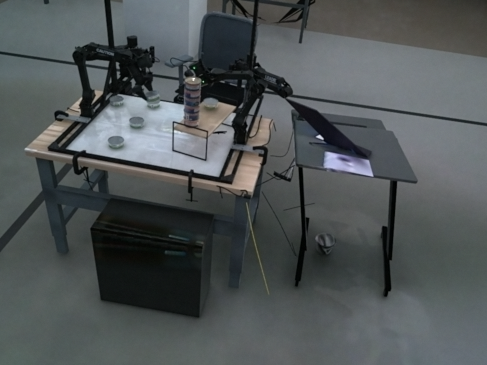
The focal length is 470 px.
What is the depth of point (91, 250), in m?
3.015
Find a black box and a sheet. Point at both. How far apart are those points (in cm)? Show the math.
Black box: pixel (175, 277), depth ≈ 250.1 cm
Sheet: pixel (365, 169), depth ≈ 232.6 cm
Offset across the image ≈ 112.0 cm
Depth offset = 250.1 − 232.6 = 17.5 cm
Straight-line distance = √(offset across the image² + depth offset²) = √(112.0² + 17.5²) = 113.4 cm
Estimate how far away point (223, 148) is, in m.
2.634
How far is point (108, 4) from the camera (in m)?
2.707
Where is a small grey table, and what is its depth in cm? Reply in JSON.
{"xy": [388, 158], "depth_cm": 243.1}
